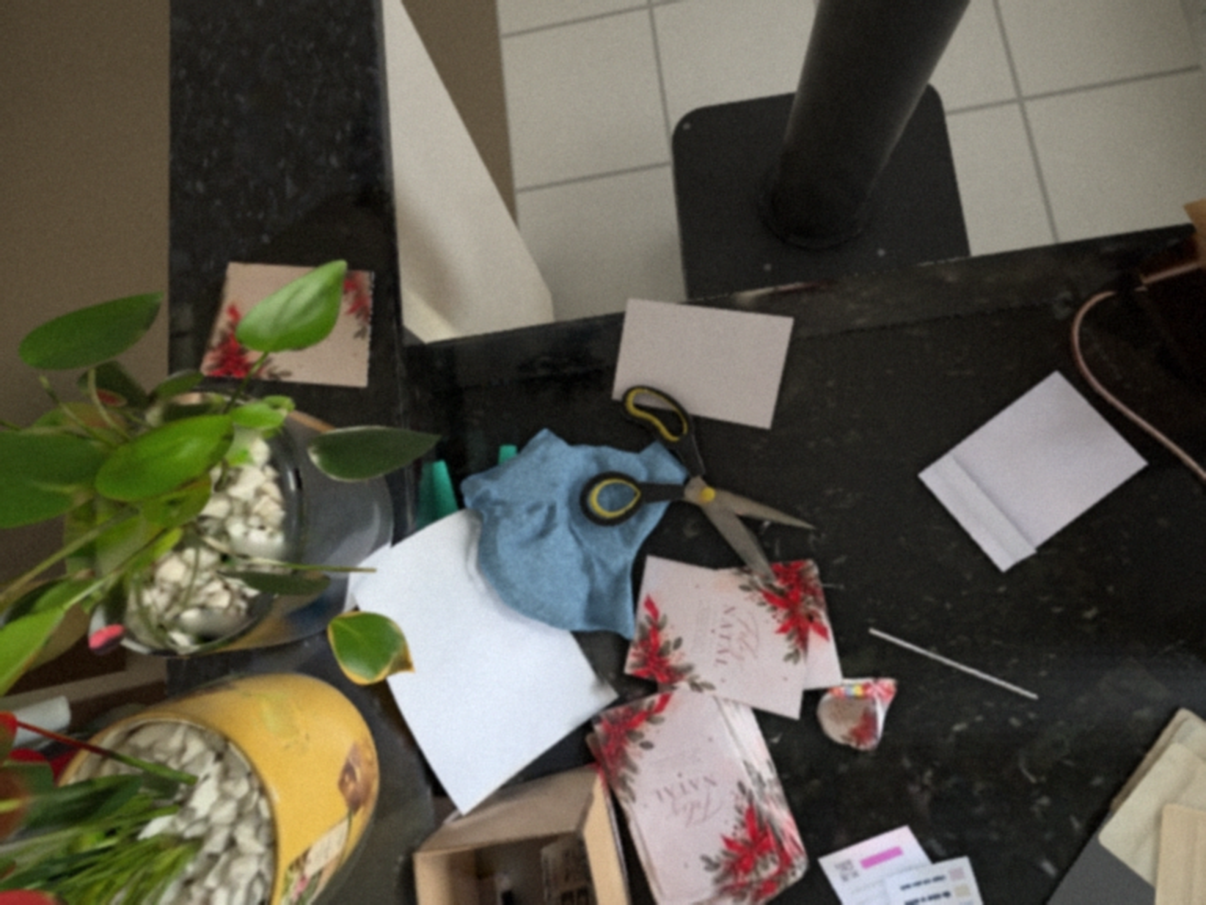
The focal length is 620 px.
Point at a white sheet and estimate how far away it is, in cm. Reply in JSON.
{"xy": [740, 387], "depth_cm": 56.0}
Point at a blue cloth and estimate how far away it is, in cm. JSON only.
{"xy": [529, 569], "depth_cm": 50.8}
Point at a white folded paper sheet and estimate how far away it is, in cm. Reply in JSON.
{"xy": [1059, 436], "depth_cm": 52.2}
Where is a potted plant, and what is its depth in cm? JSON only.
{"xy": [237, 486], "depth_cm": 38.6}
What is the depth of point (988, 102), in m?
1.49
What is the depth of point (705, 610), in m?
0.53
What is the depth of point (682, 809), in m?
0.50
